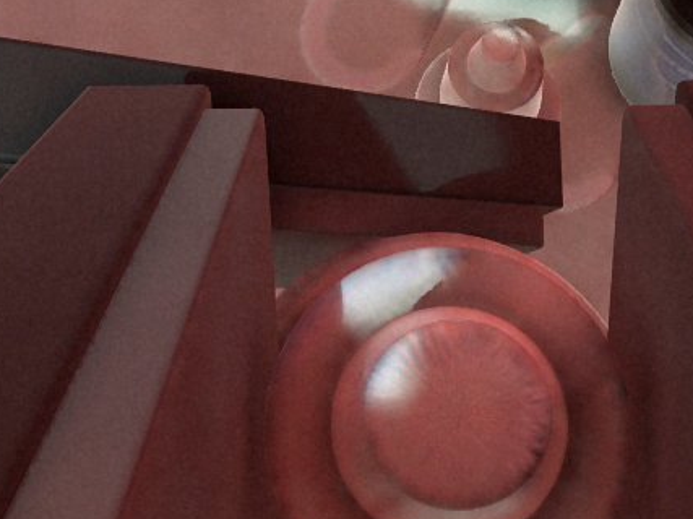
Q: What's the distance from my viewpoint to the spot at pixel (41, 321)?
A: Roughly 4.0 cm from the viewpoint.
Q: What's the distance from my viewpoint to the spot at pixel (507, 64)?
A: Roughly 20.2 cm from the viewpoint.
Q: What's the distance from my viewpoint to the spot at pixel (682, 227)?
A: Roughly 4.8 cm from the viewpoint.
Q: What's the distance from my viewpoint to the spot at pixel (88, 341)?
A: Roughly 4.0 cm from the viewpoint.
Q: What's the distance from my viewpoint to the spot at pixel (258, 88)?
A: Roughly 8.1 cm from the viewpoint.
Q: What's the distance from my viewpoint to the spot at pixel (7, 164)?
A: Roughly 7.5 cm from the viewpoint.
